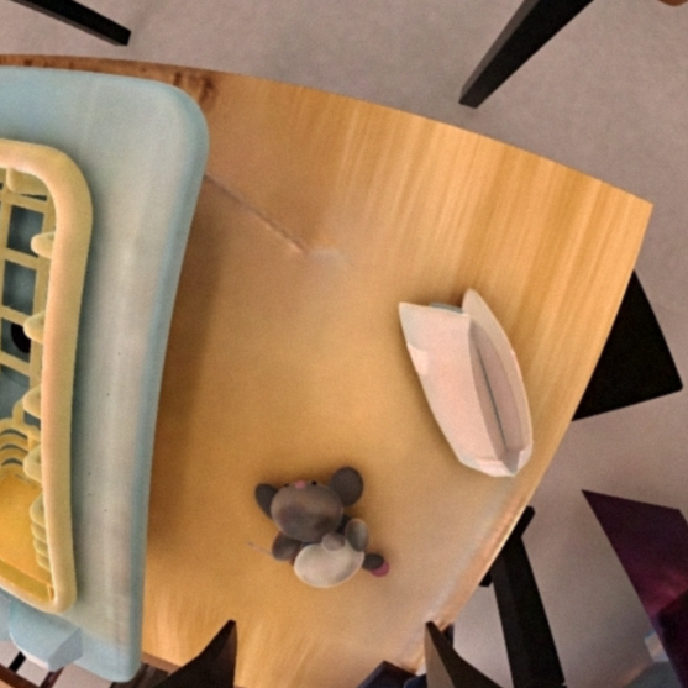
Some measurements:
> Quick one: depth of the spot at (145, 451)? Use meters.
The depth is 0.137 m.
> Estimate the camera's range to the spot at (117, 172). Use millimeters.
Somewhere near 106 mm.
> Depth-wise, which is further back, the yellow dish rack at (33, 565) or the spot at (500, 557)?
The spot at (500, 557), I'd say.
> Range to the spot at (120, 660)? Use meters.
0.173 m from the camera.
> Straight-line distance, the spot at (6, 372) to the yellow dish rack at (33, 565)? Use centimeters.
Somewhere around 9.5 cm.
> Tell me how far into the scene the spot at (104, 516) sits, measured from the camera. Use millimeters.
Around 141 mm.
